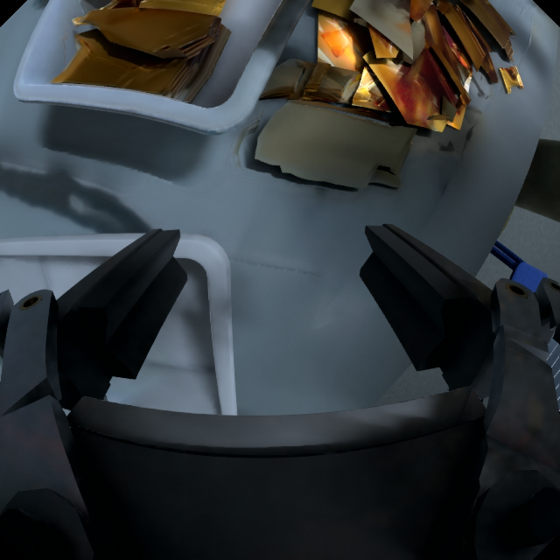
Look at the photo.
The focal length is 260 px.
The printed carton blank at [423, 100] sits 19.0 centimeters from the camera.
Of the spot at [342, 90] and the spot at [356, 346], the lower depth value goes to the spot at [342, 90].
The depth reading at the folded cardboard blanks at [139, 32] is 11.2 centimeters.
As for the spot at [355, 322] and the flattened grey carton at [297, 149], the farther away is the spot at [355, 322].
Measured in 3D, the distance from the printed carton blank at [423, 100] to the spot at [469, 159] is 9.9 centimeters.
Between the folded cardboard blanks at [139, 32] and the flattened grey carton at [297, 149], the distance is 17.2 centimeters.
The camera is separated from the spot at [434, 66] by 17.2 centimeters.
